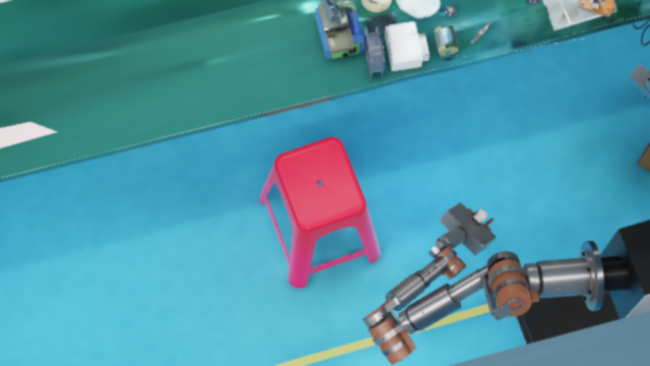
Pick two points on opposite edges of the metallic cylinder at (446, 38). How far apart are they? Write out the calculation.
True size ≈ 10.1 cm
Edge pixels: (443, 25), (450, 56)
Size in the image = √((450 - 443)² + (56 - 25)²) = 32 px
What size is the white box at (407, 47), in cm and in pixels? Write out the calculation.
True size ≈ 13.9 cm
Edge pixels: (402, 23), (411, 67)
Size in the image = √((411 - 402)² + (67 - 23)²) = 45 px
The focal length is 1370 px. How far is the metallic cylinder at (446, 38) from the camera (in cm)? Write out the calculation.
Depth = focal length · true size / size in the image = 1370 · 10.1 / 32 = 432.4 cm
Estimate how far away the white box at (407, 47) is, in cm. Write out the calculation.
Depth = focal length · true size / size in the image = 1370 · 13.9 / 45 = 423.2 cm
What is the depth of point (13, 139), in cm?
414.2
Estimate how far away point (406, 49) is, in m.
4.19
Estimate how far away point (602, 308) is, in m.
4.27
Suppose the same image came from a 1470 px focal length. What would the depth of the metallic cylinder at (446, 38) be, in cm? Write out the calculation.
Depth = focal length · true size / size in the image = 1470 · 10.1 / 32 = 464.0 cm
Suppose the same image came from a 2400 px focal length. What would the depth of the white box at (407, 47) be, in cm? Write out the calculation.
Depth = focal length · true size / size in the image = 2400 · 13.9 / 45 = 741.3 cm
